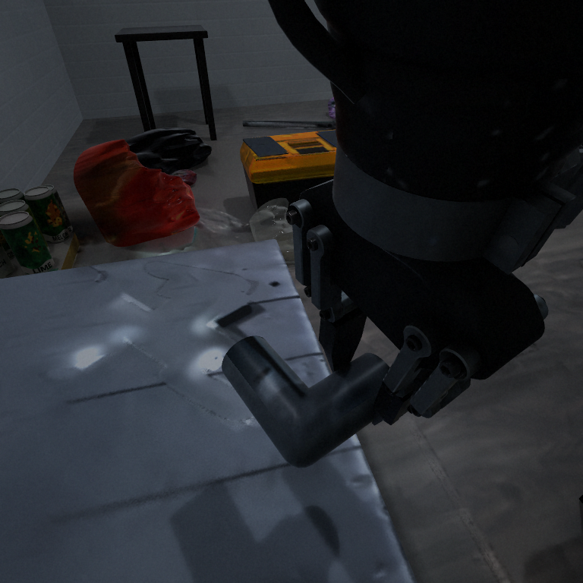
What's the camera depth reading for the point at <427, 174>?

~7.9 cm

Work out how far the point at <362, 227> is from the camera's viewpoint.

~10.1 cm

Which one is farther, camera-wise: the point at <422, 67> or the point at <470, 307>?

The point at <470, 307>

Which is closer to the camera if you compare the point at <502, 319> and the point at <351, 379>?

The point at <502, 319>

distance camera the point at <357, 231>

~10.3 cm

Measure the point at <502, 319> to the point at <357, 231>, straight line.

~4.6 cm

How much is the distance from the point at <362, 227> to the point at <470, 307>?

~3.6 cm

